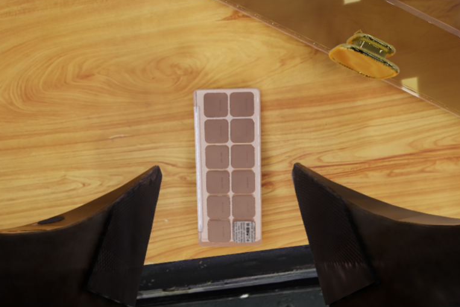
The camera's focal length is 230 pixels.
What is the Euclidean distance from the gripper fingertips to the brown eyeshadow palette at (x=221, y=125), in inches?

1.8 in.

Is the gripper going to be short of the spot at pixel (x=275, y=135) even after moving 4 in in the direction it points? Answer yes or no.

No.

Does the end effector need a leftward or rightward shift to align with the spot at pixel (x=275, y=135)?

Right.

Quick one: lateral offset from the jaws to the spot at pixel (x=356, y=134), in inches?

Right by 4.3 in.

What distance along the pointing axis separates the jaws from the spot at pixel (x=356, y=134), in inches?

1.7 in.

